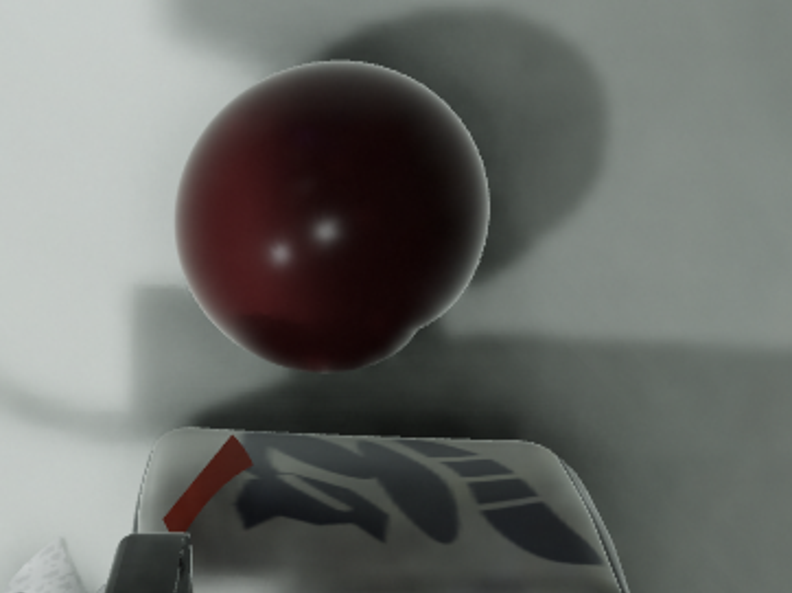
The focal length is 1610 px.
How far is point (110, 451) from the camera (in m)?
0.32
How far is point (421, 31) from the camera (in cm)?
29.5
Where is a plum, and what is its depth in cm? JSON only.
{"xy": [383, 195], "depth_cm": 25.5}
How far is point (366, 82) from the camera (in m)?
0.27
